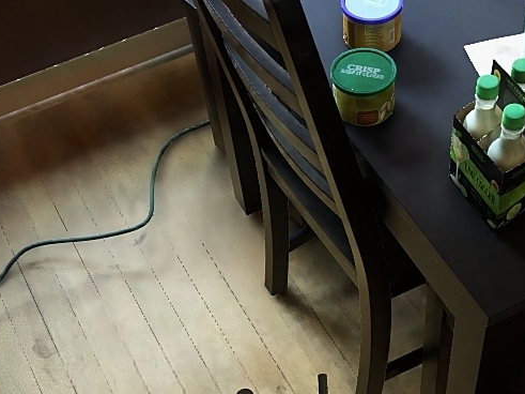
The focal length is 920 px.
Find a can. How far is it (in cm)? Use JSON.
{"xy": [364, 34], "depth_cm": 128.8}
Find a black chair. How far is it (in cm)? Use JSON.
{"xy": [326, 194], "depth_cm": 137.0}
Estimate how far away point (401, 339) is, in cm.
191.2
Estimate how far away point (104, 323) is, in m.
1.966
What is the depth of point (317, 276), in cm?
201.4
